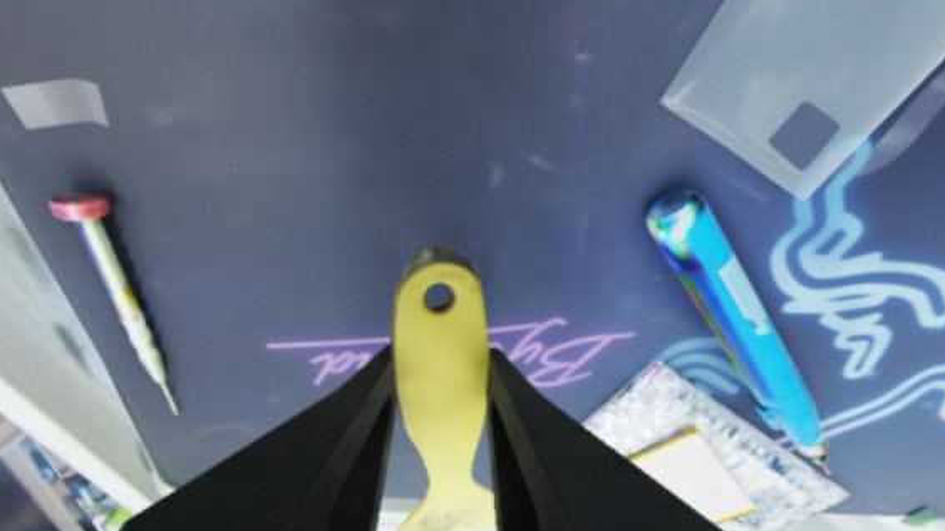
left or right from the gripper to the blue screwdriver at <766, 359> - Right
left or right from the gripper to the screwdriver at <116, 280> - Left
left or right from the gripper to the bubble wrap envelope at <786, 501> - Right
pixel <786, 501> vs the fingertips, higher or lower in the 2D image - Lower
